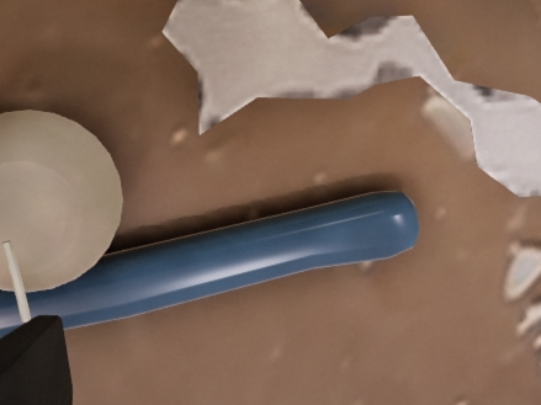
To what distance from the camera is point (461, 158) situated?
20.7 centimetres

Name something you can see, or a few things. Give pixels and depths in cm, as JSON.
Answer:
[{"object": "knife", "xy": [372, 235], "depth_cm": 19.6}, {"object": "cream ball", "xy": [53, 180], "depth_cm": 16.3}, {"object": "scrap", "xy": [232, 72], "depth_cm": 19.2}]

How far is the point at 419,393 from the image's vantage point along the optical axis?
0.22 meters

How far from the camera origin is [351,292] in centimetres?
21.0

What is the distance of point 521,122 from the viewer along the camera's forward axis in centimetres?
20.5

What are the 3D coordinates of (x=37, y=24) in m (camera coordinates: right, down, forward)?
(-0.047, -0.036, 0.186)

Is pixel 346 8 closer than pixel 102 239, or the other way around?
pixel 102 239

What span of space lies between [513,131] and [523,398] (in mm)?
68

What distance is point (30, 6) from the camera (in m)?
0.18

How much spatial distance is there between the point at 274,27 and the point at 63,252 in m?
0.06

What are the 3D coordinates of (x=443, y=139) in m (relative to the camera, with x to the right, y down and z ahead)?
(0.039, -0.014, 0.205)

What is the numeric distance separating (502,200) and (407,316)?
0.116 ft

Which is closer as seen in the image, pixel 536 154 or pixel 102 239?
pixel 102 239

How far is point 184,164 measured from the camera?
198mm

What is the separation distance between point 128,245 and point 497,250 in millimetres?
85

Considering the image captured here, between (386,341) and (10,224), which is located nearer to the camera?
(10,224)

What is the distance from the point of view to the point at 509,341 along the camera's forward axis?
219mm

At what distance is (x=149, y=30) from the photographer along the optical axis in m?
0.19
